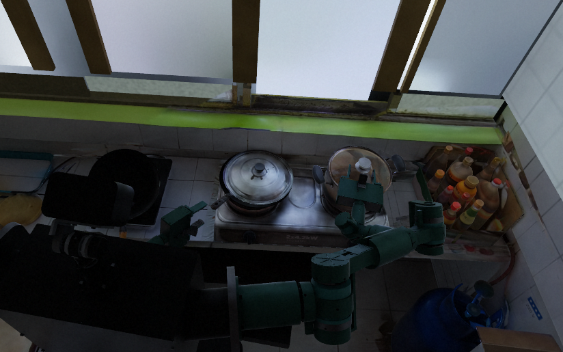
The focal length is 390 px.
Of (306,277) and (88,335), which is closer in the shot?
(88,335)

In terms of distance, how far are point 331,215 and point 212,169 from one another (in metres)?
0.60

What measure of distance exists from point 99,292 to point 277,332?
34.3cm

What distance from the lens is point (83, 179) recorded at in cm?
57.5

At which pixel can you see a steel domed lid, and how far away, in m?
(251,179), 1.565 m

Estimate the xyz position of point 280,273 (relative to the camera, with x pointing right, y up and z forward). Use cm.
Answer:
(-0.7, -47.8, 194.2)

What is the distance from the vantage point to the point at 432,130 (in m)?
1.69

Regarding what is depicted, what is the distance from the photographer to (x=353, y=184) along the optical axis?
1.36 meters

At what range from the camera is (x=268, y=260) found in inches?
77.90

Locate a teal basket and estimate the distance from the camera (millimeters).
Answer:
(1, 154), 1786 millimeters

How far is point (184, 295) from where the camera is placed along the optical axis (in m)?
0.68

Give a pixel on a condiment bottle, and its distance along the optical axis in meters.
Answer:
[472,213], 1.524 meters

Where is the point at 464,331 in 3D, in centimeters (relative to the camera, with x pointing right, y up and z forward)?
(69.3, -58.8, 154.3)

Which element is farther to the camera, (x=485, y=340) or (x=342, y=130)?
(x=342, y=130)

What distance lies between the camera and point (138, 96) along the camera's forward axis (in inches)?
63.37

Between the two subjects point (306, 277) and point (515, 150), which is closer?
point (515, 150)

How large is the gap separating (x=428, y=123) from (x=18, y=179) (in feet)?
6.03

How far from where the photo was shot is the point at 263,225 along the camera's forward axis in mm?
1558

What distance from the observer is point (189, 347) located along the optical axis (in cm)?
79.1

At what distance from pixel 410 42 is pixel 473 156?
0.61m
